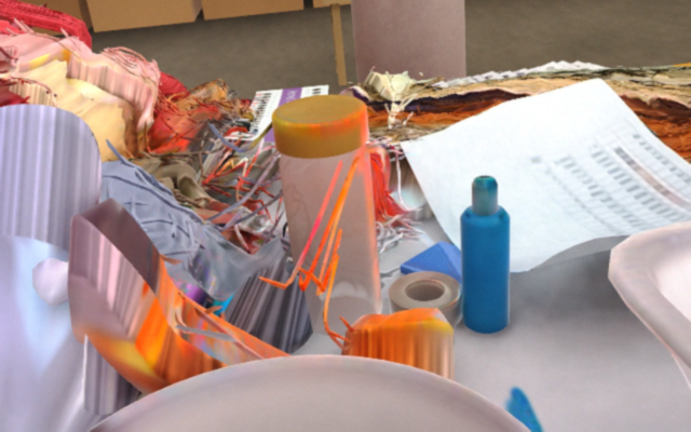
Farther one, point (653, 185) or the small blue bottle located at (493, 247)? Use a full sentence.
Of point (653, 185) and the small blue bottle located at (493, 247), the one sitting further away is point (653, 185).
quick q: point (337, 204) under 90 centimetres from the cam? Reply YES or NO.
YES
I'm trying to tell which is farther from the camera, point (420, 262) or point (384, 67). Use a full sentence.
Of point (420, 262) and point (384, 67), the more remote from the camera is point (384, 67).
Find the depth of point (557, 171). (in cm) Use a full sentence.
Along the camera's viewing axis, point (557, 171) is 63.5 centimetres out.
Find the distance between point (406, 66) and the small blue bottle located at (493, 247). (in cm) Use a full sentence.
Point (406, 66) and the small blue bottle located at (493, 247) sit about 59.9 centimetres from each other.
